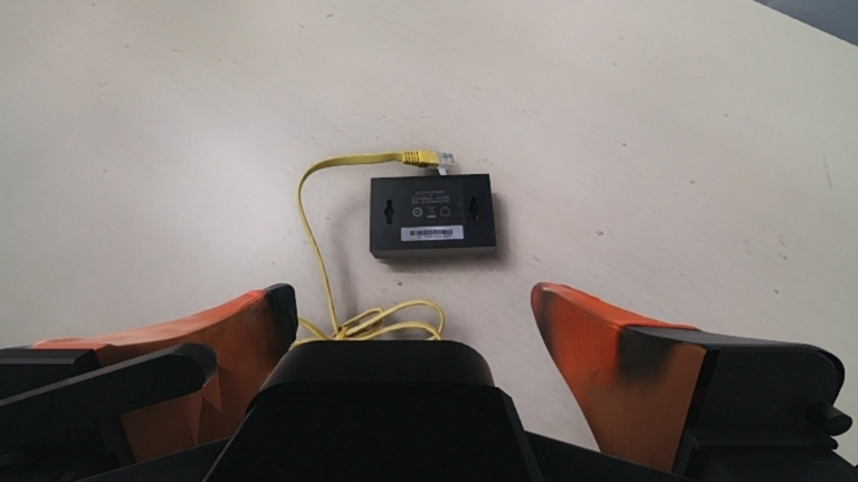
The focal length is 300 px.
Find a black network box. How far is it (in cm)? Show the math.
Position in the image: (456, 204)
Endpoints: (369, 218), (493, 213)
Apparent size = √((493 − 369)² + (218 − 213)²) = 124 px
Physical size ≈ 8.2 cm
Distance = focal length × physical size / apparent size = 300 × 8.2 / 124 = 19.8 cm
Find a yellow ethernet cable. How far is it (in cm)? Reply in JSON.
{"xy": [435, 155], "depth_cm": 22.0}
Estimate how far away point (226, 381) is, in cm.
8.2
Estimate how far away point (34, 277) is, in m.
0.212
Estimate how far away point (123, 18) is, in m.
0.278
